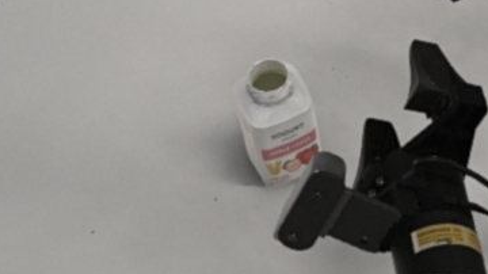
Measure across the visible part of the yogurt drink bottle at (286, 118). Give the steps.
Real size ~ 6.4 cm
Edge pixels: (242, 129), (314, 112)
Size in pixels = sqrt((314 - 242)**2 + (129 - 112)**2) = 74 px
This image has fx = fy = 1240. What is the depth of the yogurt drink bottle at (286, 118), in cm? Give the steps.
Distance = focal length * real size / size in pixels = 1240 * 6.4 / 74 = 107.2 cm
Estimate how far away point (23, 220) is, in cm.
109.0
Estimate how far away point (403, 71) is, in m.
1.17
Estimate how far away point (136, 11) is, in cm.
123.0
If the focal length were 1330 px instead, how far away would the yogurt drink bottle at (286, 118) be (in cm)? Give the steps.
Distance = focal length * real size / size in pixels = 1330 * 6.4 / 74 = 115.0 cm
